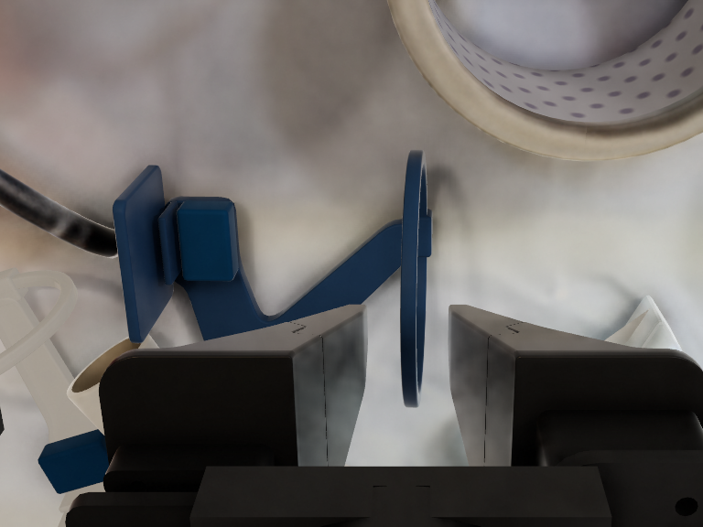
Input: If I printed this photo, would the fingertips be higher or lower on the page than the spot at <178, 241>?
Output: Lower.
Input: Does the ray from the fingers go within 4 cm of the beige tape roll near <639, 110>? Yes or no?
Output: No.
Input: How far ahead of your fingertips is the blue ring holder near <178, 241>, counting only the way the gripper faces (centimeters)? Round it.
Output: 5 cm.
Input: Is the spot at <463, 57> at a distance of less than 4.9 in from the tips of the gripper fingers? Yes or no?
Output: Yes.
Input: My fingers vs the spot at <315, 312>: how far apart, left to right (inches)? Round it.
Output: Left: 1 in.
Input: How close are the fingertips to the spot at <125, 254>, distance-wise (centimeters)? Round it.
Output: 7 cm.
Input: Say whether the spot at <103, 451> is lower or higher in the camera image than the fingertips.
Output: Lower.
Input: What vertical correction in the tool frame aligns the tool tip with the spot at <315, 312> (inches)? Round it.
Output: Down: 1 in.
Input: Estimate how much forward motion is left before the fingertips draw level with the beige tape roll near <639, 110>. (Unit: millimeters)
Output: 16 mm.
